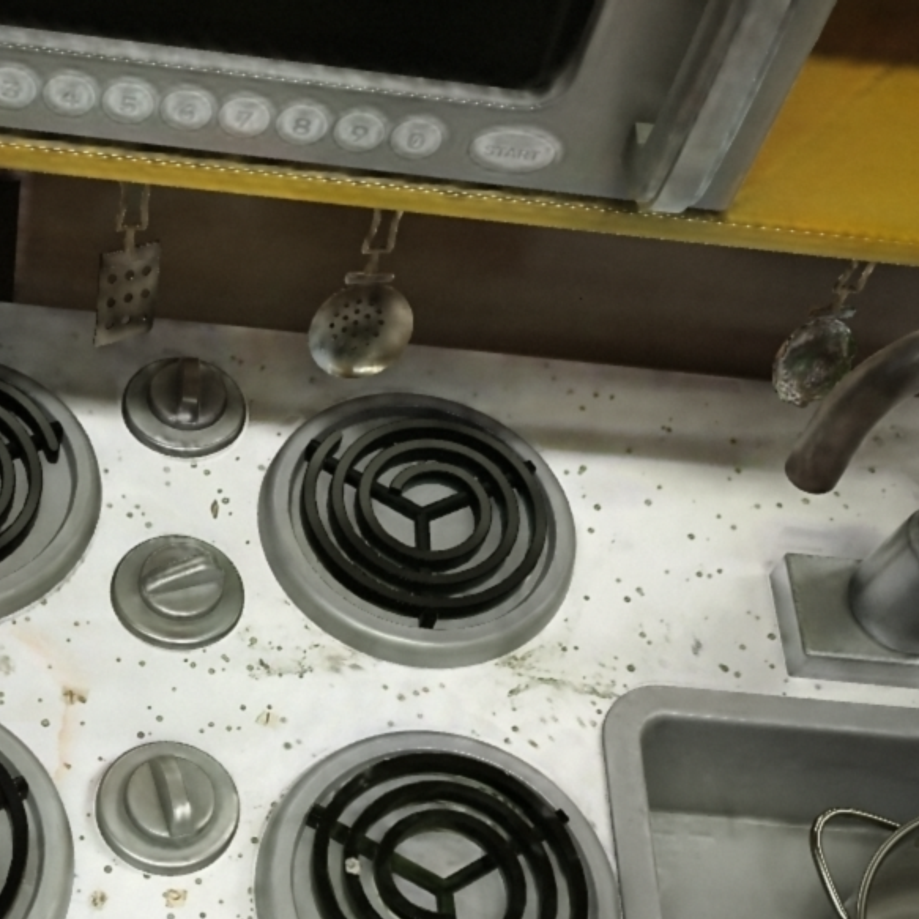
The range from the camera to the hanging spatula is 71 centimetres.
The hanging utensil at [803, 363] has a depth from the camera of 74 centimetres.
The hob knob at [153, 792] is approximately 3 centimetres in width.
